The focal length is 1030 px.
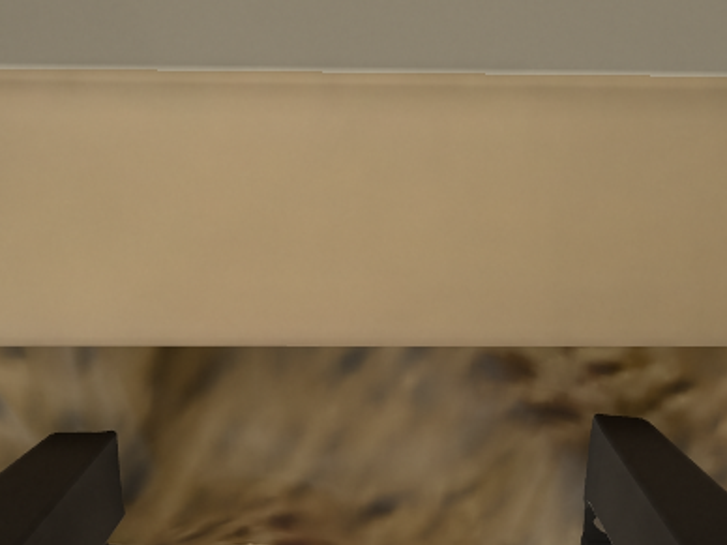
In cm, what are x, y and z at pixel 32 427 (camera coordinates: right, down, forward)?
(-3.0, 1.4, 9.6)

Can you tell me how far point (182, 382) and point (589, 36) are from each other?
68 millimetres

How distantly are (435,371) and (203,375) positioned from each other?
0.073ft

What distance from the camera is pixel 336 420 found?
0.102 meters

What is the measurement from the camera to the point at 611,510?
0.309 ft

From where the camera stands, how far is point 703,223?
0.136 ft

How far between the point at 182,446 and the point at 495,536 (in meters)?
0.034

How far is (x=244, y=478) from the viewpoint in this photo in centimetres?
10.2

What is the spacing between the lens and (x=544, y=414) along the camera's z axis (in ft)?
0.337

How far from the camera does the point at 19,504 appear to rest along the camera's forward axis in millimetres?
81

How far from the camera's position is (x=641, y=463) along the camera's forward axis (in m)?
0.089

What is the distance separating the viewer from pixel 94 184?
40 millimetres

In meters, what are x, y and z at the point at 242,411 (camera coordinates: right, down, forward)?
(-0.012, 0.013, 0.100)

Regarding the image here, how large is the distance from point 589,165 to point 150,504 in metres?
0.073

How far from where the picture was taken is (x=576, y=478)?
0.105 meters

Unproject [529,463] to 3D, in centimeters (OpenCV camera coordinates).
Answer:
(1.7, 2.0, 10.5)
